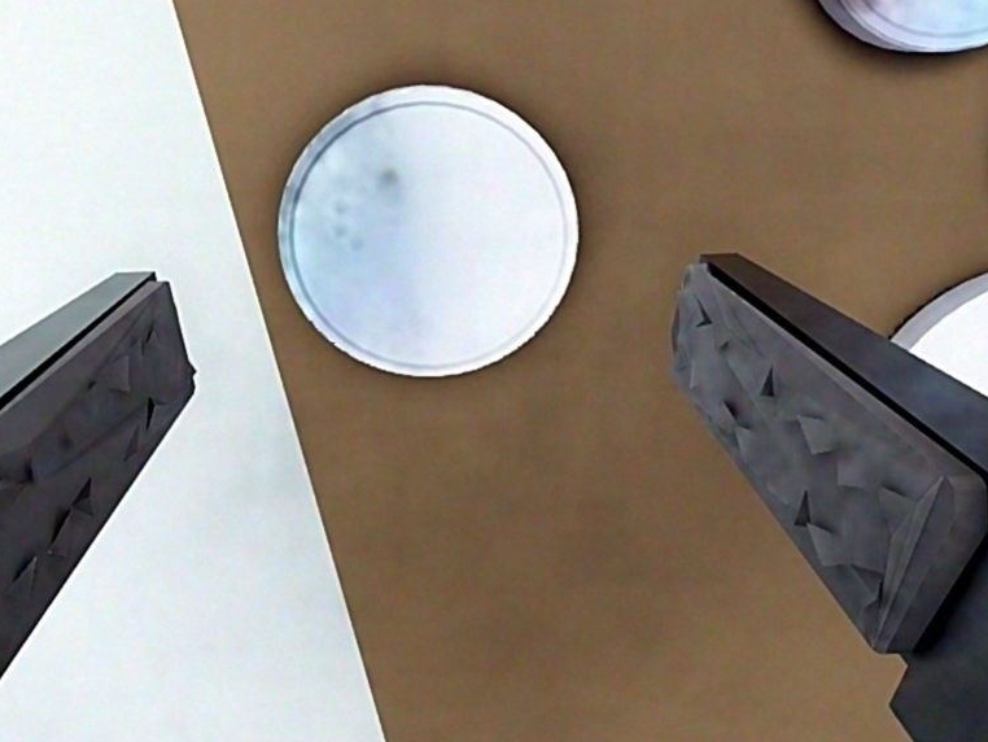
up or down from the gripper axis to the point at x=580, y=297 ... Down
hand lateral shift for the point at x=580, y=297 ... Right by 1.1 inches
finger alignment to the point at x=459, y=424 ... Right by 0.2 inches, down by 1.6 inches
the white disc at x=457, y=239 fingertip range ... 1.2 inches
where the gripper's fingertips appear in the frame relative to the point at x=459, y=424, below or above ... Above
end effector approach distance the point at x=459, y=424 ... 1.5 inches
